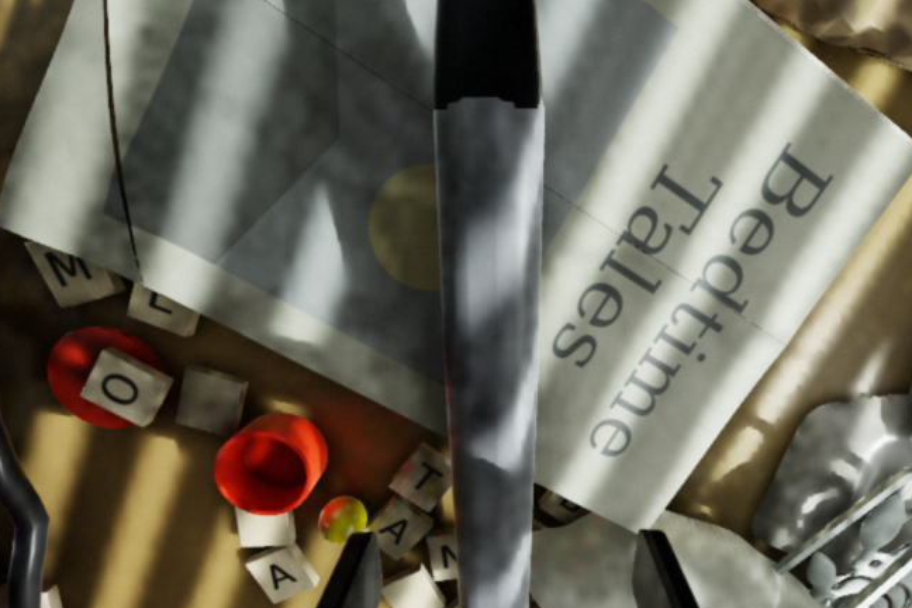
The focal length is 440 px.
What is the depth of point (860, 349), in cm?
16.0
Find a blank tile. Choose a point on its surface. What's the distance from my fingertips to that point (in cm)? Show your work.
Where the fingertips would meet: at (507, 536), depth ≈ 12.4 cm
Blank tile: at (221, 394), depth ≈ 14.2 cm
Ahead = object depth - fingertip depth = 14.2 - 12.4 = 1.8 cm
Right of the fingertips ≈ -9.3 cm
Down from the fingertips ≈ -3.9 cm
Straight-line distance = sqrt(ahead^2 + right^2 + down^2) = sqrt(1.8^2 + (-9.3)^2 + (-3.9)^2) = 10.2 cm
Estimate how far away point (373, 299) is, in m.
0.121
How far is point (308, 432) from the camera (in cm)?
14.6
